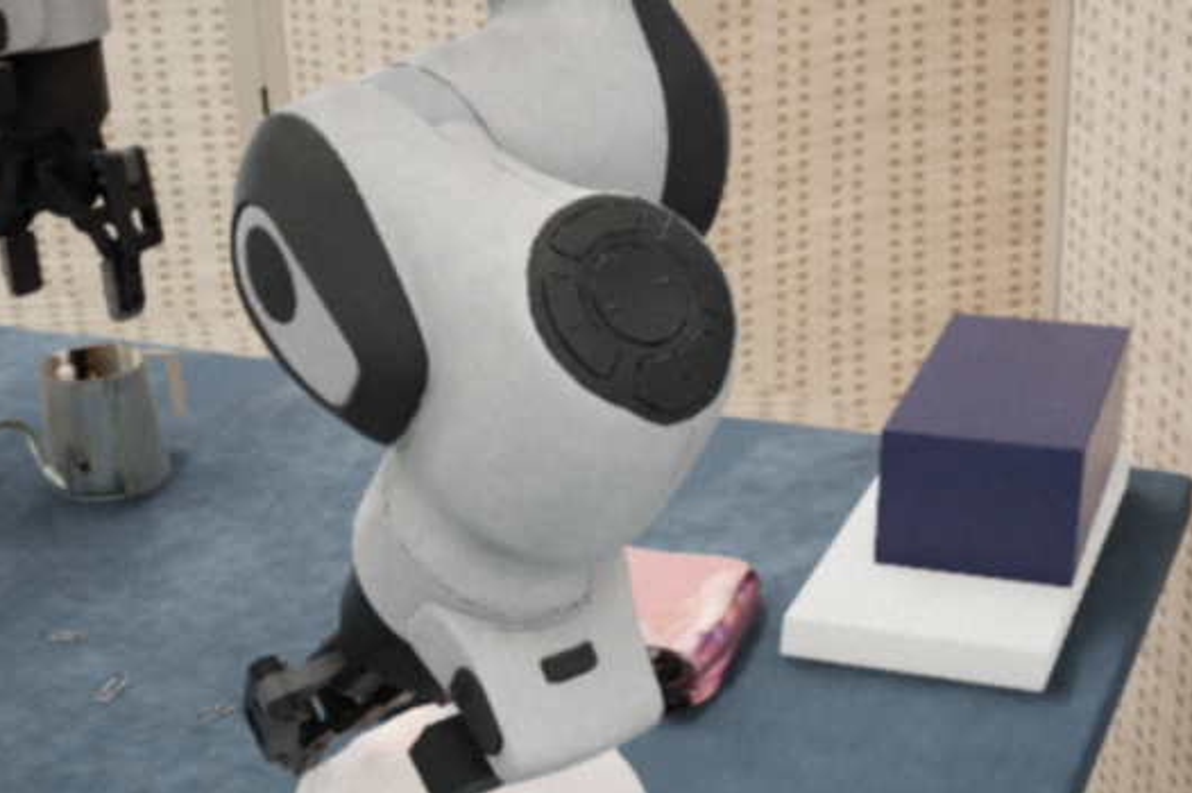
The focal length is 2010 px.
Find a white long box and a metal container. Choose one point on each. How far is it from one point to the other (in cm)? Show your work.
White long box: at (875, 615), depth ≈ 102.5 cm
Metal container: at (87, 408), depth ≈ 122.2 cm
Difference across the image ≈ 46.6 cm
Depth difference = 122.2 − 102.5 = 19.7 cm
Total distance = √(difference across the image² + depth difference²) = √(46.6² + 19.7²) = 50.6 cm
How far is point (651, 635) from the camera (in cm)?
101.0
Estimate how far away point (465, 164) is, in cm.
61.3
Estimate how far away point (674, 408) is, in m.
0.587
